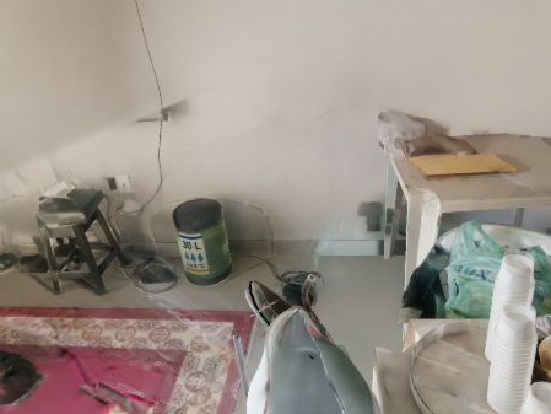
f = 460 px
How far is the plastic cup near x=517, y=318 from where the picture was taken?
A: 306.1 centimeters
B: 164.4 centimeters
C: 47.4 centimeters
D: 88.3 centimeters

D

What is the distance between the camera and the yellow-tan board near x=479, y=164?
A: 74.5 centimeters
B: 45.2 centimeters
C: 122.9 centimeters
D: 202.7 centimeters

D

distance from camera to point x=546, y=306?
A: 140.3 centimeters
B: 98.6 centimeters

A

